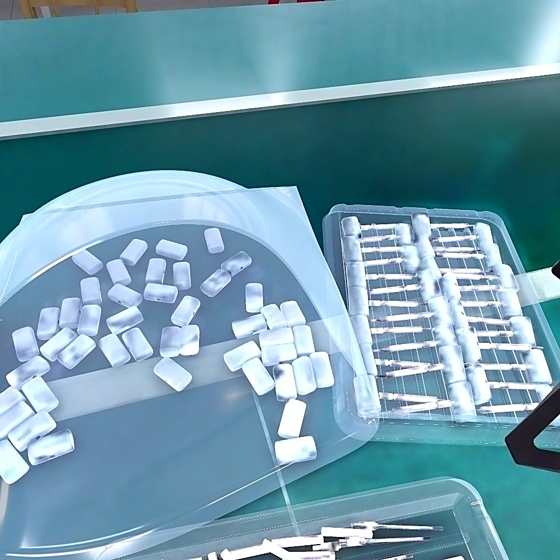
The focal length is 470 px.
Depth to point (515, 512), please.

37.2 cm

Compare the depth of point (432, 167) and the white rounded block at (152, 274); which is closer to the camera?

The white rounded block at (152, 274)

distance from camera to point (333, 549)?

34.4 cm

